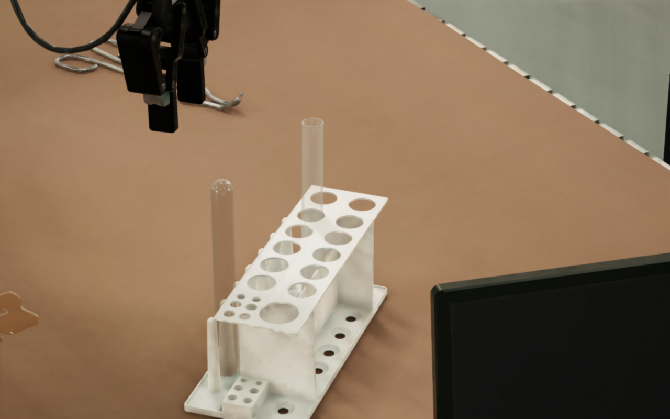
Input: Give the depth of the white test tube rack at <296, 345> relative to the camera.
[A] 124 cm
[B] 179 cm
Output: B
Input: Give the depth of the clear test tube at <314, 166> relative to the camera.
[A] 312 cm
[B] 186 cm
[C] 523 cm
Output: B
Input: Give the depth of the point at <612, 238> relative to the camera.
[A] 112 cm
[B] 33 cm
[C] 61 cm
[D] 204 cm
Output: D
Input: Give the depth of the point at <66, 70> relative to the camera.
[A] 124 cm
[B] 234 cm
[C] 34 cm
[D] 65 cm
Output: B
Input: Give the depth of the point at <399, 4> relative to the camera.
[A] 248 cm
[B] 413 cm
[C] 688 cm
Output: A
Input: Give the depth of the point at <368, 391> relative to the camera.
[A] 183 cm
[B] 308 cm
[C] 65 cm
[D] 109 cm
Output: A
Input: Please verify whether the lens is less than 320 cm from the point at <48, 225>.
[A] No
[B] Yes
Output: B
